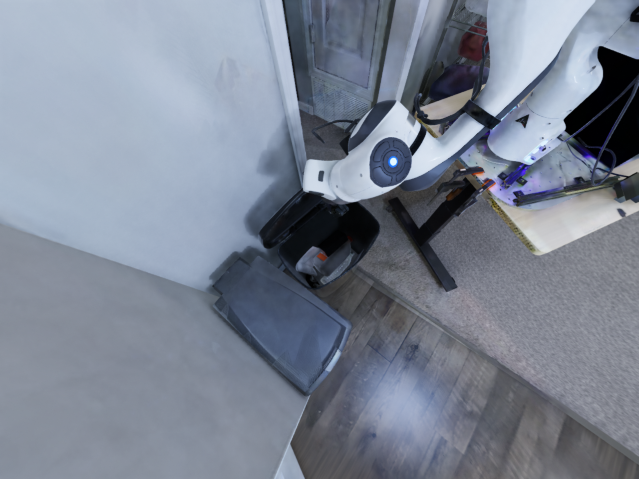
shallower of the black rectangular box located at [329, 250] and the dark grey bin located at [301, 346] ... the dark grey bin
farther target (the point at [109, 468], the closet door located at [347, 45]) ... the closet door located at [347, 45]
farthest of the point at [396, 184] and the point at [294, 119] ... the point at [294, 119]
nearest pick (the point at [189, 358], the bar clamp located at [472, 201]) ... the point at [189, 358]
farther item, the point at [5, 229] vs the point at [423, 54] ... the point at [423, 54]
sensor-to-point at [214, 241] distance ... 0.744 metres
